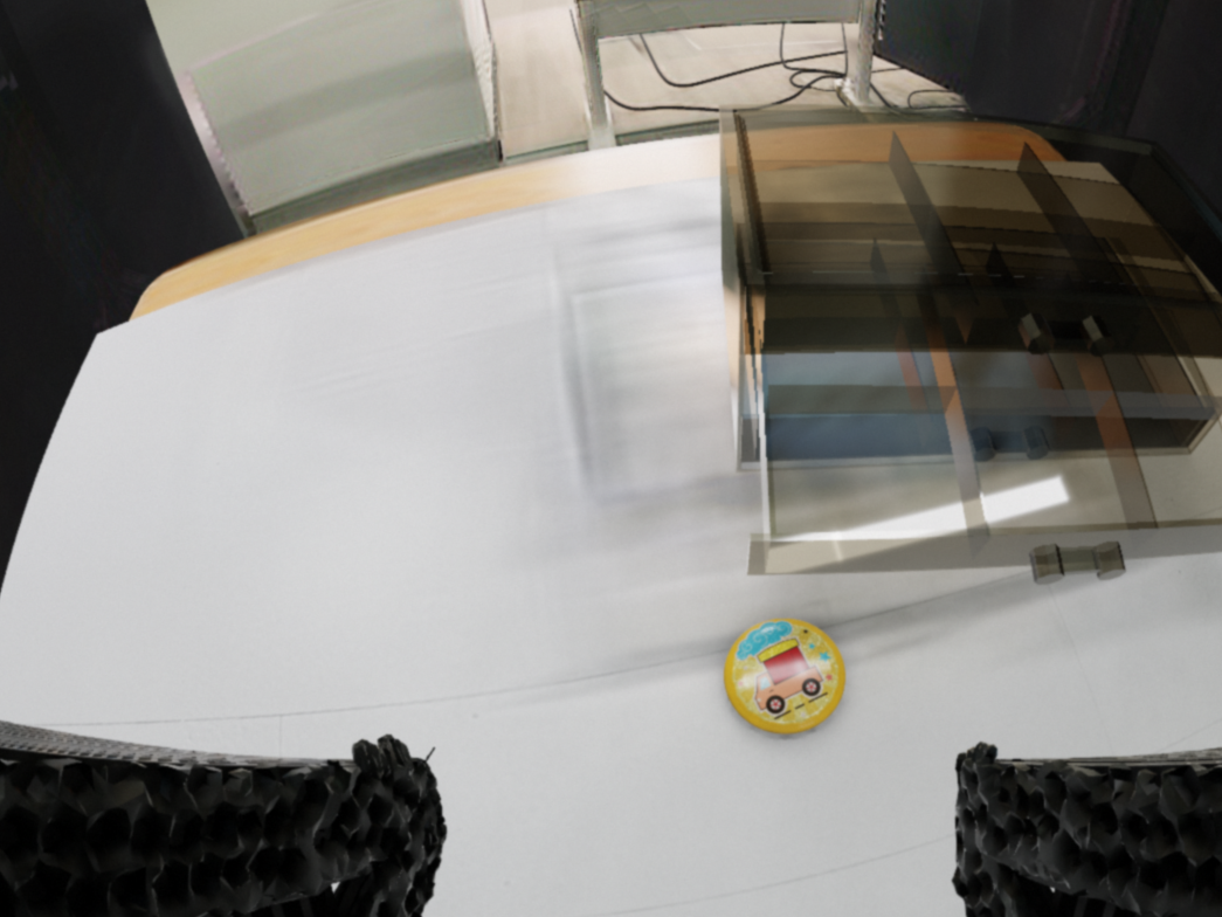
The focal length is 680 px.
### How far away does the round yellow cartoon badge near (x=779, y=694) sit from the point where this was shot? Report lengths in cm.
about 22.3 centimeters

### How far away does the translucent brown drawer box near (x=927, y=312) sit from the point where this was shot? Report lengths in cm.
about 21.1 centimeters

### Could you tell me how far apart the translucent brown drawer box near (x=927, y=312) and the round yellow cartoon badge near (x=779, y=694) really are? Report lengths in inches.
about 5.4 inches

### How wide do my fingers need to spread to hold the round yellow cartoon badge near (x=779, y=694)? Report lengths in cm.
about 4.3 centimeters

